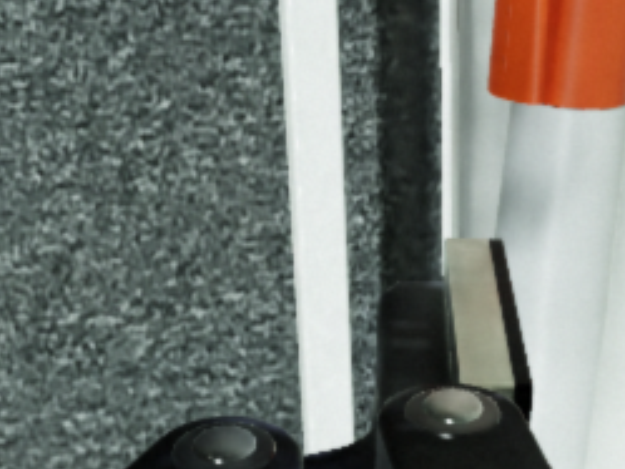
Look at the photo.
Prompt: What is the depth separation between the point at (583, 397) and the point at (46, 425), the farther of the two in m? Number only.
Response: 0.731

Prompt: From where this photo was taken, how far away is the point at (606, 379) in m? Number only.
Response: 0.205

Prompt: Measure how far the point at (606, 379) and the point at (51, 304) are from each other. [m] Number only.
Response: 0.714

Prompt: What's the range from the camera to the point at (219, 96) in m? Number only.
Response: 0.864

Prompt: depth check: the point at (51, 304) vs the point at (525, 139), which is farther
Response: point at (51, 304)

